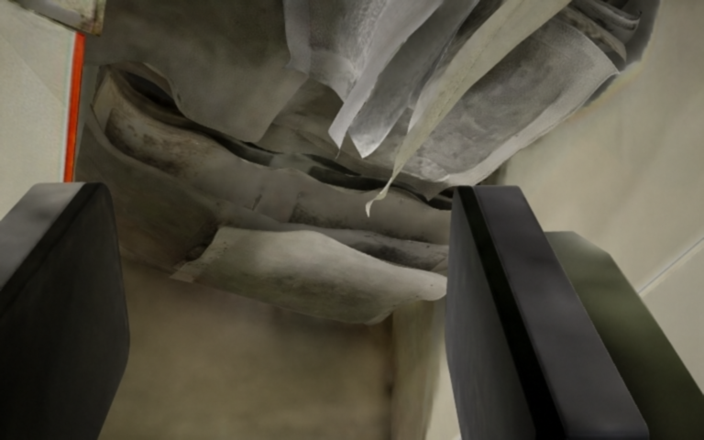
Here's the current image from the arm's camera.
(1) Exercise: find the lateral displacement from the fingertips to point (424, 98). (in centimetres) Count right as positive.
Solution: 2
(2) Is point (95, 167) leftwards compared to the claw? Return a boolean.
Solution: true
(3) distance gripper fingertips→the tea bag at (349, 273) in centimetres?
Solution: 15
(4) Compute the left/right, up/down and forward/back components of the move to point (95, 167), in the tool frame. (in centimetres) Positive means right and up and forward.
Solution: (-7, -5, 14)
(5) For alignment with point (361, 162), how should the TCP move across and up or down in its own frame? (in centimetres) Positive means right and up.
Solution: (1, -5)
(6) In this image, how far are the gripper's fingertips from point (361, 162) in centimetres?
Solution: 14
